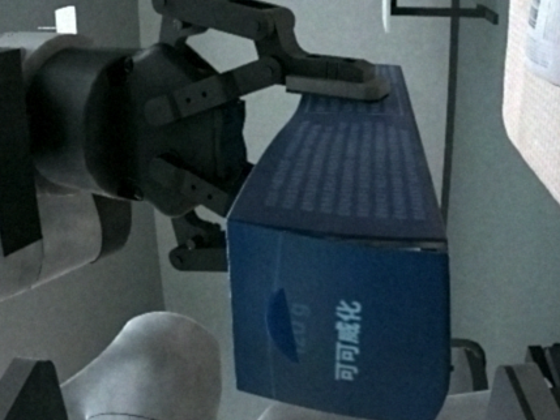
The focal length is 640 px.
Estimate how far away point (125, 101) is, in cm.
29.1
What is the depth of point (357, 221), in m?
0.139
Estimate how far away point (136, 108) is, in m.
0.291
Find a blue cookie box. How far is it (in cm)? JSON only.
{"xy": [358, 317], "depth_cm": 13.4}
